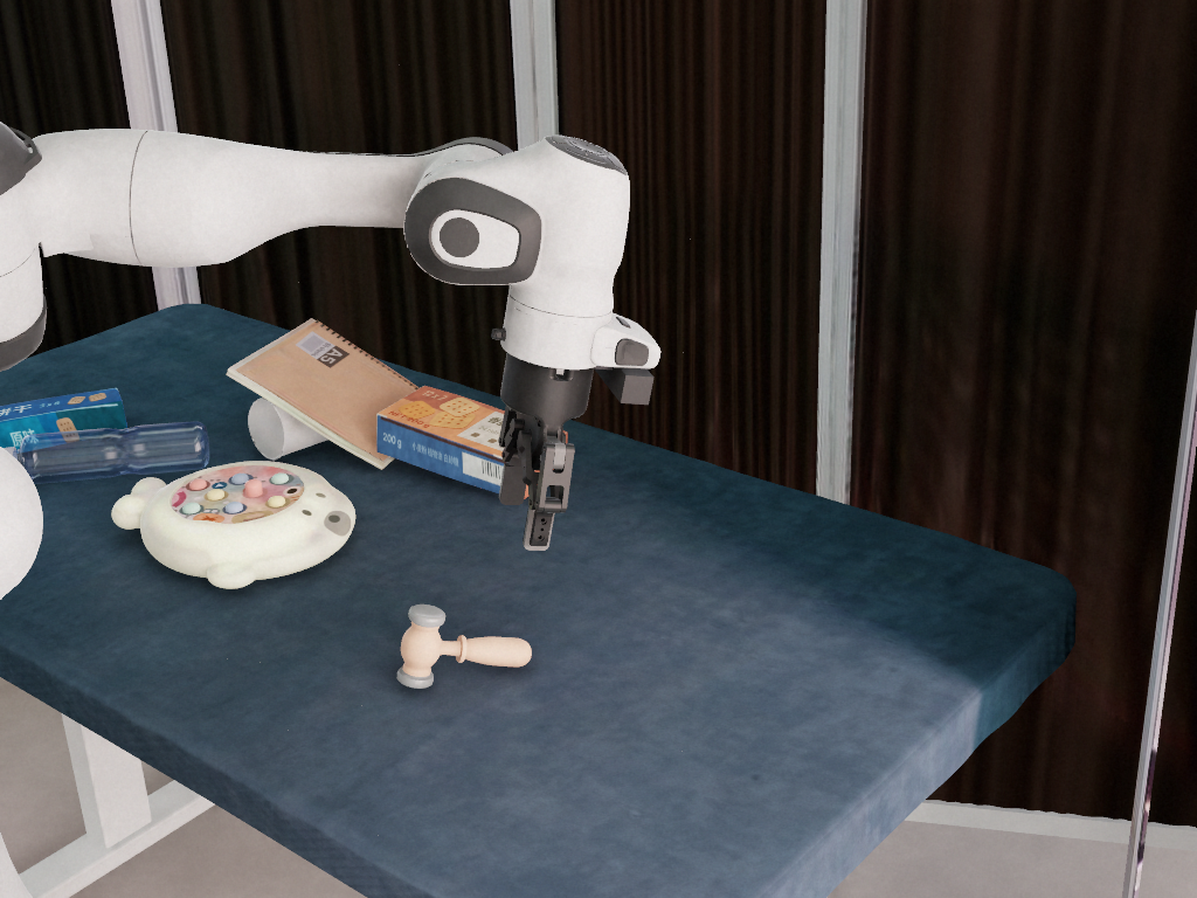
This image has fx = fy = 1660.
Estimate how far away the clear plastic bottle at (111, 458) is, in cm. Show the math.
Real size ≈ 5.6 cm
Endpoints: (109, 428), (113, 476)
Size in pixels = √((113 - 109)² + (476 - 428)²) = 48 px
Distance = focal length × real size / size in pixels = 1660 × 5.6 / 48 = 193.7 cm
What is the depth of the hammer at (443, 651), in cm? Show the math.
Real size ≈ 9.8 cm
Endpoints: (402, 641), (504, 666)
Size in pixels = √((504 - 402)² + (666 - 641)²) = 105 px
Distance = focal length × real size / size in pixels = 1660 × 9.8 / 105 = 154.9 cm
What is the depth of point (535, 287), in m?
1.344
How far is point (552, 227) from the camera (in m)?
1.322
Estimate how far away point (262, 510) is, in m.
1.705
